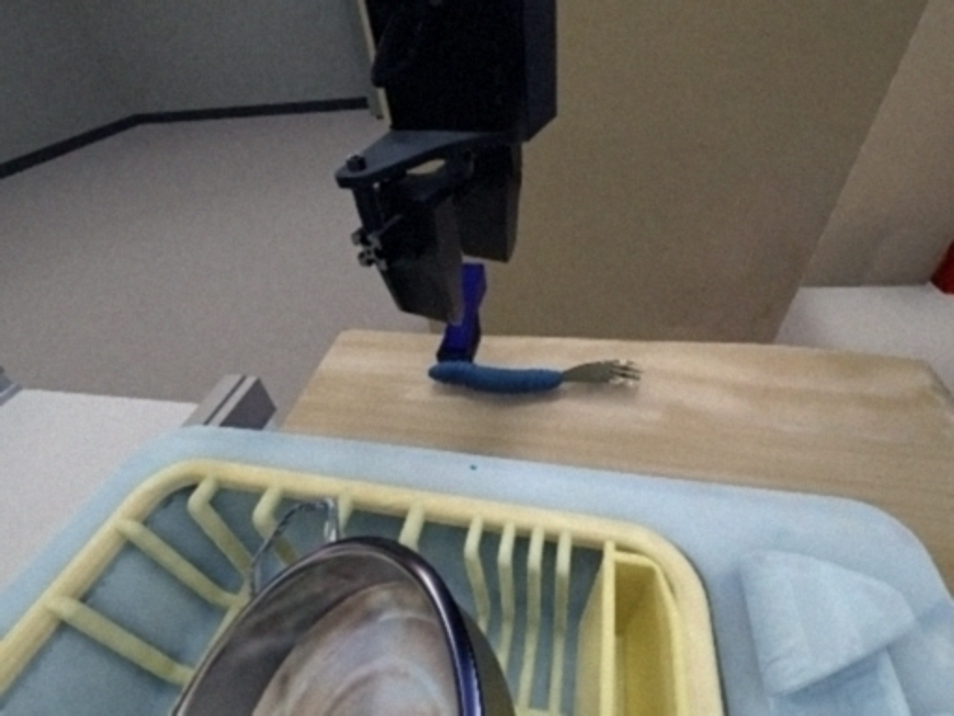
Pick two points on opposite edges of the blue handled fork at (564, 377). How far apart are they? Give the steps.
Physical size ≈ 13.3 cm
Endpoints: (430, 377), (640, 377)
Size in pixels = 640 - 430 = 210 px
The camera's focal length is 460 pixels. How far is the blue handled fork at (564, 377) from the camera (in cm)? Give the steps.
Distance = focal length × physical size / size in pixels = 460 × 13.3 / 210 = 29.1 cm
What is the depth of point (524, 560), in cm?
15.7
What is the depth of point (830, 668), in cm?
9.4
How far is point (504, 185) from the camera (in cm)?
18.2
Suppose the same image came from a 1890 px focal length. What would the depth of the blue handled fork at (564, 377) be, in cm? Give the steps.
Distance = focal length × physical size / size in pixels = 1890 × 13.3 / 210 = 119.7 cm
